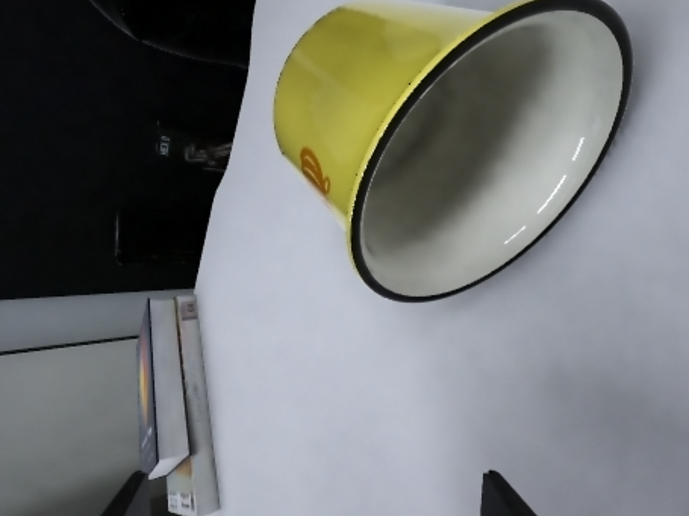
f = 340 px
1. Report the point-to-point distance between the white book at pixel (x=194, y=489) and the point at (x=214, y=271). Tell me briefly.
About 281 mm apart.
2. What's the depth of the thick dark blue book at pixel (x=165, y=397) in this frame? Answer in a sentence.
Its depth is about 487 mm.
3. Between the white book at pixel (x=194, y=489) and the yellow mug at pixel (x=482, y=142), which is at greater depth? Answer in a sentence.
The white book is more distant.
